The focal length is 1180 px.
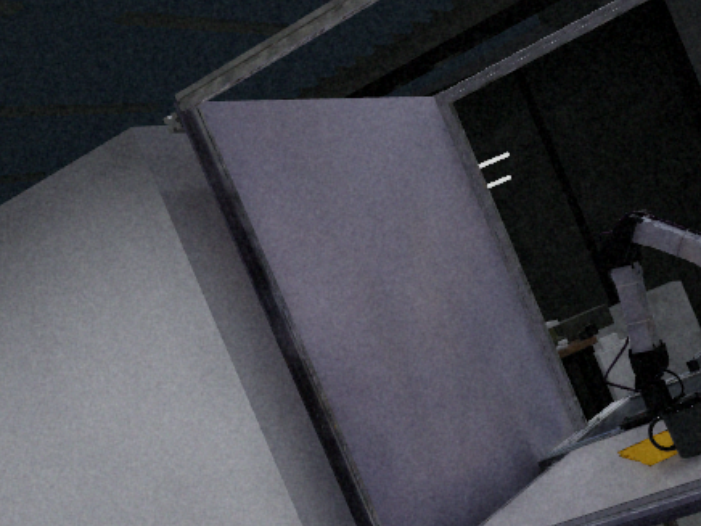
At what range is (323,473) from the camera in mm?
2231

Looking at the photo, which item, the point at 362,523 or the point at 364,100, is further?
the point at 364,100

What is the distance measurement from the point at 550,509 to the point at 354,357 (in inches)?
18.73

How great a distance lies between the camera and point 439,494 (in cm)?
232.3

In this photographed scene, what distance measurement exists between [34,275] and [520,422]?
111.2 centimetres

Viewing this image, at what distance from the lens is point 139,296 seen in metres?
2.230

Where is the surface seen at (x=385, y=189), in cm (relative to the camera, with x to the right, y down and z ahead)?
(7.8, -16.2, 262.5)

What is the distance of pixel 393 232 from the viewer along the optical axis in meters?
2.579

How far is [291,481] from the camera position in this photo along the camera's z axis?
2147 millimetres

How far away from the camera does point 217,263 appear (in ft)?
7.304

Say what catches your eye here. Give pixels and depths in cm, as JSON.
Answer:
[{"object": "dark green mug", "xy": [692, 423], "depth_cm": 196.5}]

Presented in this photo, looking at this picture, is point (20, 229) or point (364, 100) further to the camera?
point (364, 100)

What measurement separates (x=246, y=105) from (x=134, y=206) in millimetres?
298

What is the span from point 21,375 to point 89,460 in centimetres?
21.9

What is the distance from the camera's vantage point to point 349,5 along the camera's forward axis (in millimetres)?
1895

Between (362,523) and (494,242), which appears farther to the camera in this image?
(494,242)

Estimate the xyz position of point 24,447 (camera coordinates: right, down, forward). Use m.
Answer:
(-0.644, 0.370, 2.430)

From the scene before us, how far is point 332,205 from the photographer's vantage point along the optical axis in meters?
2.422
